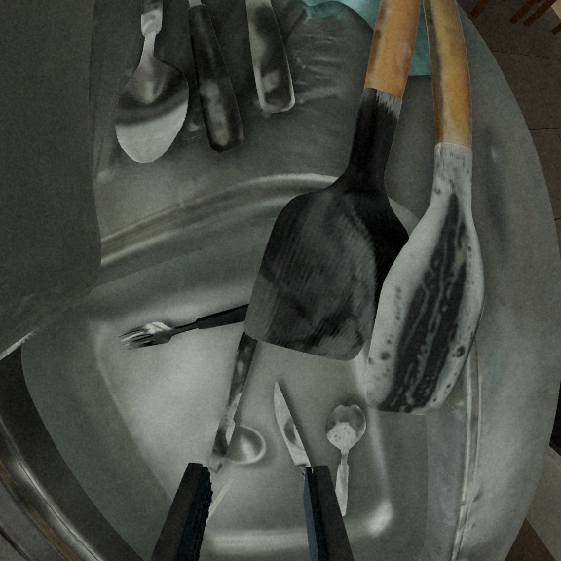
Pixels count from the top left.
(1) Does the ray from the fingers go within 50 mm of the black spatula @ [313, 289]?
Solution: no
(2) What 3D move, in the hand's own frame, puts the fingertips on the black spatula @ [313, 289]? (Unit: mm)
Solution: 25 mm to the right; 73 mm up; 47 mm forward
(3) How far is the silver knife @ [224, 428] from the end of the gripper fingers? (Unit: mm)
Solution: 196 mm
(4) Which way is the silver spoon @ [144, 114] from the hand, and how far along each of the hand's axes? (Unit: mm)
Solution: 58 mm to the left; 161 mm up; 42 mm forward
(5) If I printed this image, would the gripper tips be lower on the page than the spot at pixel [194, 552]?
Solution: no
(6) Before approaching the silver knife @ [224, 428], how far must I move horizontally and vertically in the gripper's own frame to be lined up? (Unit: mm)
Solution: 45 mm to the left; 95 mm down
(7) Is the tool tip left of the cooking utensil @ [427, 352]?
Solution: yes
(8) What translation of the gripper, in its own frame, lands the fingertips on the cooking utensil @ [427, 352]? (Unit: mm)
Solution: 76 mm to the right; 47 mm up; 24 mm forward
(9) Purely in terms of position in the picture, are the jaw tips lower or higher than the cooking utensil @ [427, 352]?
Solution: lower
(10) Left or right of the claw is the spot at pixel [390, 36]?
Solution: right
